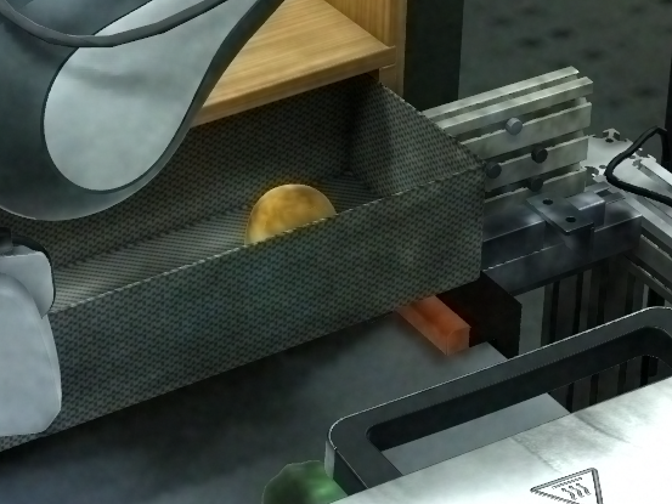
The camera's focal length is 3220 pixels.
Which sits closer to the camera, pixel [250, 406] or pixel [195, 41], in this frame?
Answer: Pixel [195, 41].
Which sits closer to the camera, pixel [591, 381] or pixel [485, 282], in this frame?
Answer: Pixel [485, 282].
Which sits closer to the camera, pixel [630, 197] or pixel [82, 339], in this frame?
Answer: Pixel [82, 339].
